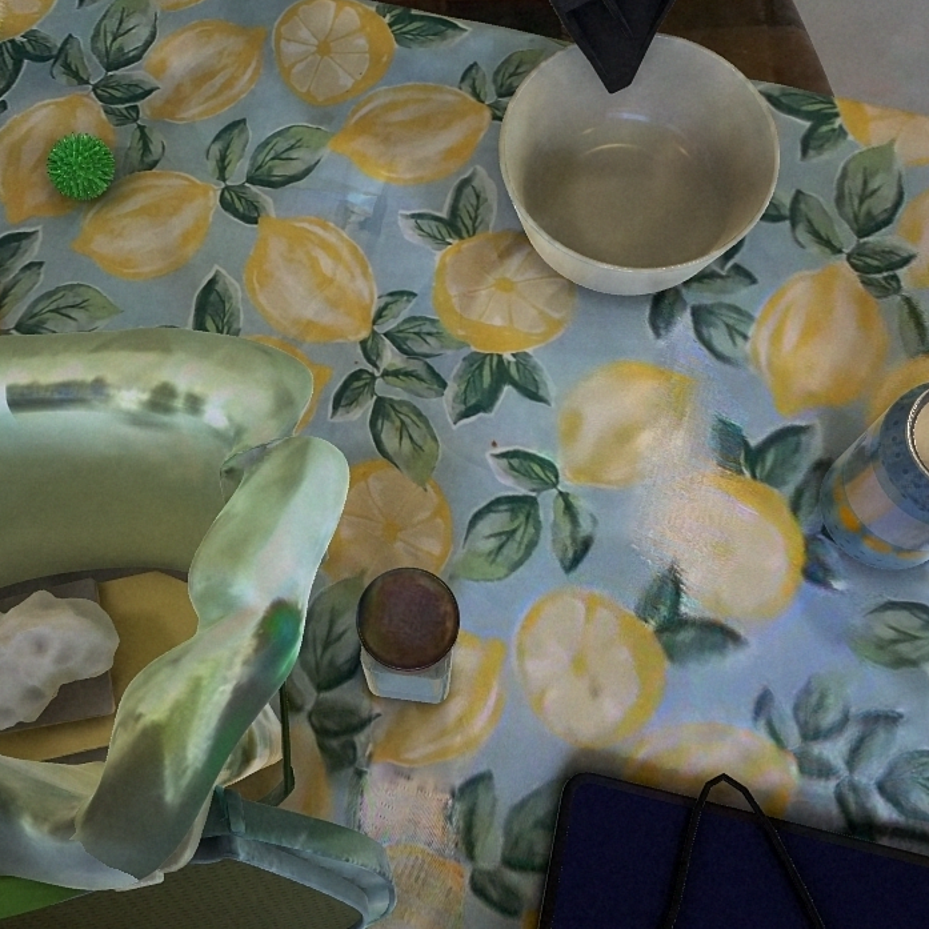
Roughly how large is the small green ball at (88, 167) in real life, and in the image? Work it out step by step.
Actual span ≈ 3.8 cm
Edges: (48, 159), (113, 173)
Span in the image = √((113 − 48)² + (173 − 159)²) = 66 px
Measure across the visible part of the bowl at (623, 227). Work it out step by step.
Actual span ≈ 14.9 cm
Edges: (527, 236), (742, 74)
Span in the image = √((742 − 527)² + (236 − 74)²) = 269 px
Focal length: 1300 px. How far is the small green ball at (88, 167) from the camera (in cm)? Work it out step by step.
Depth = focal length × actual span / span in the image = 1300 × 3.8 / 66 = 74.8 cm
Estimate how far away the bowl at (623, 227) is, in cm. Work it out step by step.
Depth = focal length × actual span / span in the image = 1300 × 14.9 / 269 = 72.0 cm
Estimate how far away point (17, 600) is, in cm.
66.3
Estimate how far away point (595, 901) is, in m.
0.610
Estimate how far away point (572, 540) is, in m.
0.680
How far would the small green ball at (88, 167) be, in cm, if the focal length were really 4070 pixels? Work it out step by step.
Depth = focal length × actual span / span in the image = 4070 × 3.8 / 66 = 234.3 cm
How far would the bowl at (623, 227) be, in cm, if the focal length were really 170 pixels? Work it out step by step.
Depth = focal length × actual span / span in the image = 170 × 14.9 / 269 = 9.4 cm
